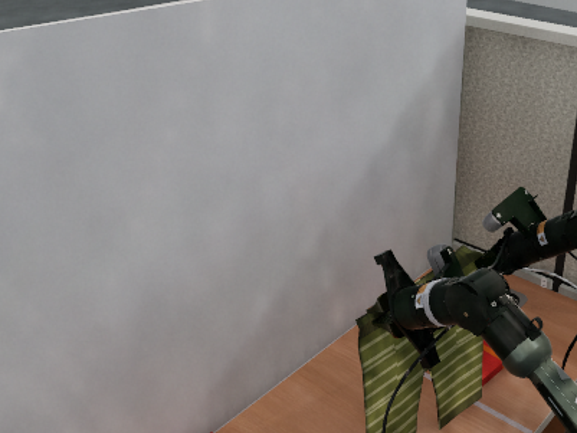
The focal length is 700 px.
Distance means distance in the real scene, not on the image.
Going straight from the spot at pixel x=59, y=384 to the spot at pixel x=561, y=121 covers 107cm.
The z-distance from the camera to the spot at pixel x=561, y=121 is 144cm.
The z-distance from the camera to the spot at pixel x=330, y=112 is 127cm.
